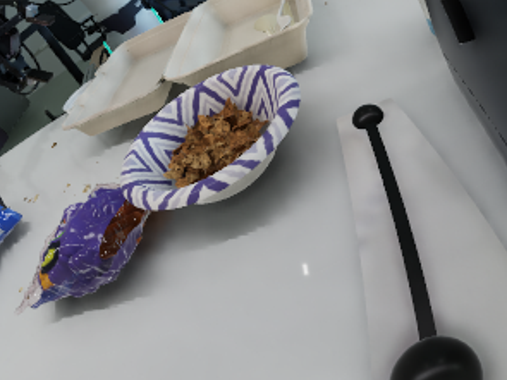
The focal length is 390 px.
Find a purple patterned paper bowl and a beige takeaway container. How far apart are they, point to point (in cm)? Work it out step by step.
Purple patterned paper bowl: pixel (136, 183), depth: about 26.7 cm
Beige takeaway container: pixel (136, 78), depth: about 51.1 cm
Gap in the image plane: about 13.9 cm
Depth gap = 51.1 - 26.7 = 24.4 cm
Total distance = sqrt(gap in the image plane^2 + depth gap^2) = sqrt(13.9^2 + 24.4^2) = 28.1 cm
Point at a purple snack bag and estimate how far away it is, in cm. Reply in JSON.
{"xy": [74, 255], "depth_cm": 23.1}
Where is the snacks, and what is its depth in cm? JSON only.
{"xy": [213, 128], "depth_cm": 29.7}
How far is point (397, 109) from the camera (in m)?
0.23
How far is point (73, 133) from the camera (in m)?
0.56
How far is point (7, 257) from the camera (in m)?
0.39
